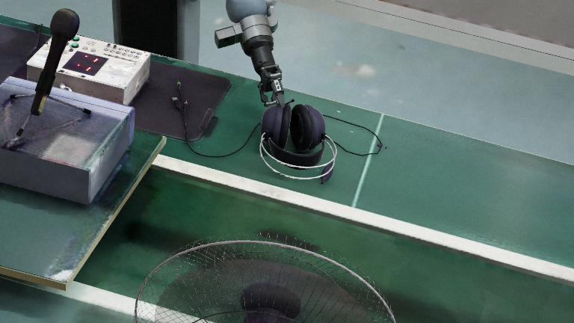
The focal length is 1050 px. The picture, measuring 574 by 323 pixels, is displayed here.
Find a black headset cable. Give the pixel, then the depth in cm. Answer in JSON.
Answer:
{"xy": [179, 107], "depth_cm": 237.4}

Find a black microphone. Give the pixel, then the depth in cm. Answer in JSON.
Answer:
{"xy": [68, 23], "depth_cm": 199.1}

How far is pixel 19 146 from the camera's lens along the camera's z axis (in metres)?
1.913

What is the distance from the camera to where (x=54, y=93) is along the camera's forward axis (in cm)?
207.3

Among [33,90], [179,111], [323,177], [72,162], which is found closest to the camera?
[72,162]

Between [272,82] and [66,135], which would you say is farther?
[272,82]

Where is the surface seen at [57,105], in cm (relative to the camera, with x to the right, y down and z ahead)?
(-44.7, -10.8, 203.9)

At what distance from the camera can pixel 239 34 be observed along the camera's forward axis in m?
2.359

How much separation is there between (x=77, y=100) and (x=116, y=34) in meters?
0.785

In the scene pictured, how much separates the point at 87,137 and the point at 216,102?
20.19 inches

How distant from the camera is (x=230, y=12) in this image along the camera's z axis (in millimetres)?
2383

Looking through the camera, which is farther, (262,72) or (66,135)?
(262,72)

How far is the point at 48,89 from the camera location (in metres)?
1.958

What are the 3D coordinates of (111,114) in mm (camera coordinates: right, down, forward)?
(-341, -91, 2040)

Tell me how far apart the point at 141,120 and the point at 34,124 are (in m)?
0.380

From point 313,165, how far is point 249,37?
34.5 centimetres

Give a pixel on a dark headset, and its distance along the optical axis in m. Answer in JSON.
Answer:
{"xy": [314, 131], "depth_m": 2.254}

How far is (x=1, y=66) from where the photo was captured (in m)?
2.427

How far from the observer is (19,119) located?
1984 millimetres

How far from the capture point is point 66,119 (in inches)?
78.97
